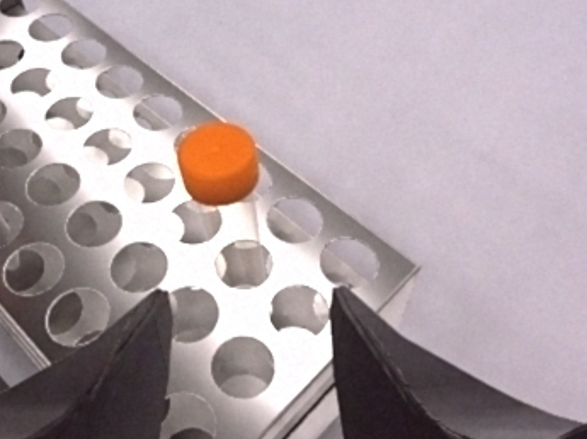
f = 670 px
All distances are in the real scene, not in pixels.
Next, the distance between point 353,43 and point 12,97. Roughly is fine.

Roughly 20 centimeters in a straight line.

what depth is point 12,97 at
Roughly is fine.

Around 25 centimeters.

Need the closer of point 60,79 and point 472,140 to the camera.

Should be point 60,79.

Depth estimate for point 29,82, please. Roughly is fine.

The depth is 30 centimeters.

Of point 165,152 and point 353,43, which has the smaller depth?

Going with point 165,152.

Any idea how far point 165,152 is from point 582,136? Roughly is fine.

Estimated: 22 centimeters.

